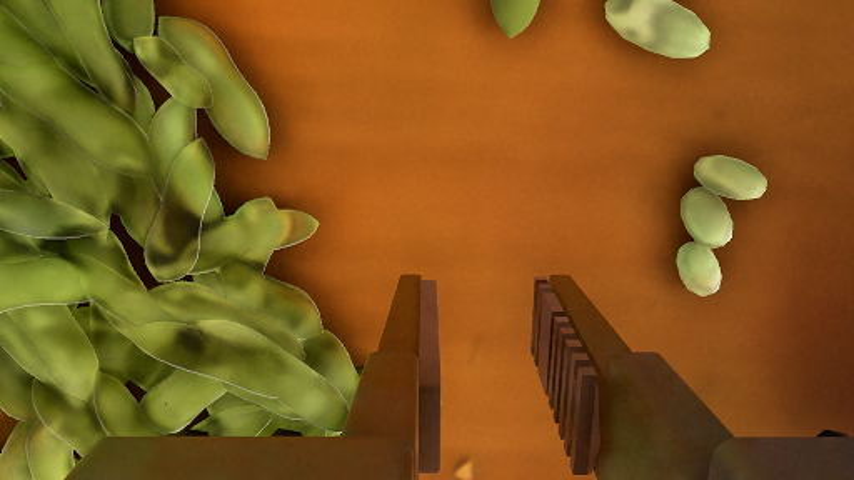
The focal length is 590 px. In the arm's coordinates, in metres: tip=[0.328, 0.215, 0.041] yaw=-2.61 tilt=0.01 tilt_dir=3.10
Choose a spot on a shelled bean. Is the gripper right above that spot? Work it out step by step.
Shelled bean: at (683, 34)
Going straight down, the gripper lands at: (469, 250)
Error right in the picture ≈ 0.046 m
Error up in the picture ≈ 0.052 m
Picture right, in the arm's axes = (cos(yaw), sin(yaw)) = (cos(-2.61), sin(-2.61)) = (-0.862, -0.507)
Picture up, in the arm's axes = (-sin(yaw), cos(yaw)) = (0.507, -0.862)
Move = error right × picture right + error up × picture up = 0.046 × (-0.862, -0.507) + 0.052 × (0.507, -0.862) = (-0.013, -0.068) m
Goal = tip + move = (0.328, 0.215) + (-0.013, -0.068) = (0.315, 0.147) m
Length of the move = √((-0.013)² + (-0.068)²) = 0.069 m
Lined up (within 0.02 m)? 0.069 ≥ 0.02, so no
